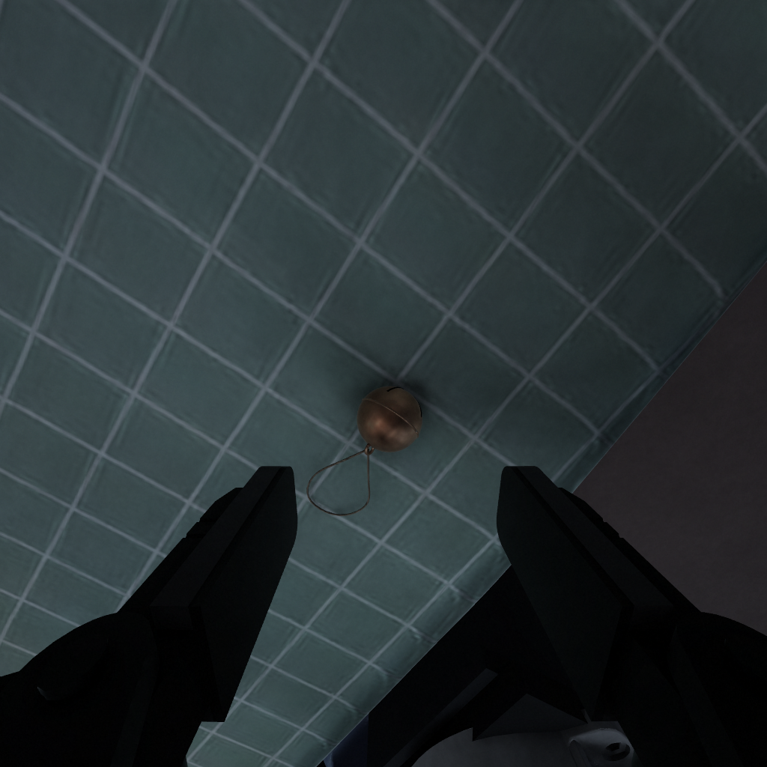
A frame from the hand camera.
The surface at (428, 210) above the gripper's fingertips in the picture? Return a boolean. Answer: True
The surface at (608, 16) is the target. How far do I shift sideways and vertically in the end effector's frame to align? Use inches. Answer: Right 2.9 inches, up 5.6 inches
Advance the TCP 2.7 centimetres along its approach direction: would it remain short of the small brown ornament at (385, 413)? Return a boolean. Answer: True
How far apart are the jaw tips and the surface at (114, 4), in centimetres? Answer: About 18.5 centimetres
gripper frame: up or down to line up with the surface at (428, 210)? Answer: Up
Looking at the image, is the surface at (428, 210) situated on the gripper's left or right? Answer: Right
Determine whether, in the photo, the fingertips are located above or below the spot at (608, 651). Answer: Above
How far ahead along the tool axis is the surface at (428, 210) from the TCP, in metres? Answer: About 0.065 metres
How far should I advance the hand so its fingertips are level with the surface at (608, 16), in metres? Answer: About 0.065 metres
